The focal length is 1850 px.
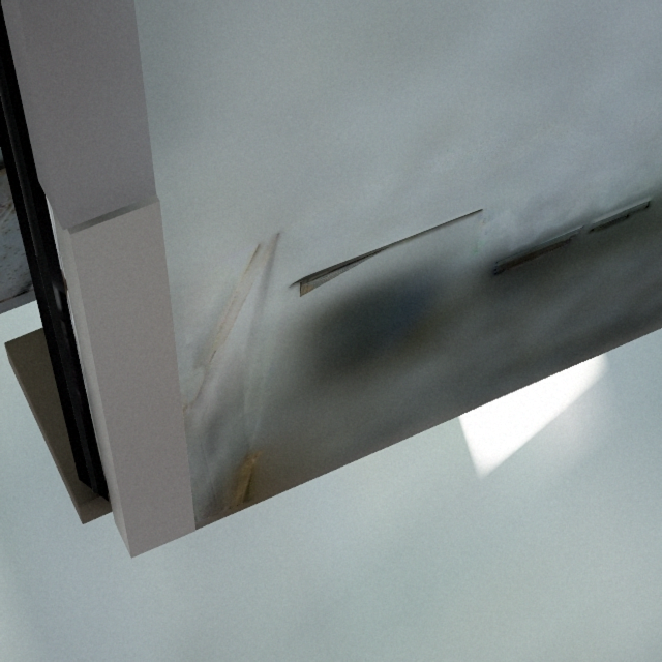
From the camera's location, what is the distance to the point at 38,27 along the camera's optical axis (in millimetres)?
2888

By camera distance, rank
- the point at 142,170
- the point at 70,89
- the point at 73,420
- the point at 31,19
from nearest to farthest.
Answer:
the point at 31,19 < the point at 70,89 < the point at 142,170 < the point at 73,420

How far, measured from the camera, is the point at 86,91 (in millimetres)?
3072

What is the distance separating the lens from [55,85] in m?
3.022

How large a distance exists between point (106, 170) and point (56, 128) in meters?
0.182

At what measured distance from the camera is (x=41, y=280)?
3790mm

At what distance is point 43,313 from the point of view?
392.7cm

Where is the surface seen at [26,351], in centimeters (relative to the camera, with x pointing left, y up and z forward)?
(79.7, -5.3, 483.5)

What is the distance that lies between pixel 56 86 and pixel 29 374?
187.7 cm

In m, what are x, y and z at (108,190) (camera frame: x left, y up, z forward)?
(0.402, 0.253, 3.331)

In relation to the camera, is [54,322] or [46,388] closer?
[54,322]

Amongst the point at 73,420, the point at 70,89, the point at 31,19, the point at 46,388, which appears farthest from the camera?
the point at 46,388

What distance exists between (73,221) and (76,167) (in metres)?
0.161

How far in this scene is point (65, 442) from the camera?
4.704 metres

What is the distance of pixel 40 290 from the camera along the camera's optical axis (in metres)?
3.834

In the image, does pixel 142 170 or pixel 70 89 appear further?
pixel 142 170

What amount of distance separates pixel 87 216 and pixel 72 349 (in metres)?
0.660

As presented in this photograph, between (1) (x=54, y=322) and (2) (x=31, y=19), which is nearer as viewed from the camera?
(2) (x=31, y=19)

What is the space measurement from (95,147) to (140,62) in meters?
0.207

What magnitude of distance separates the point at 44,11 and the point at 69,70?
0.528ft

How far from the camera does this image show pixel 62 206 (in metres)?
3.306

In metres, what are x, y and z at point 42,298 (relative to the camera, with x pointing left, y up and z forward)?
(0.602, 0.068, 3.862)

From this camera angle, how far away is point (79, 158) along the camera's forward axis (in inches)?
126.52
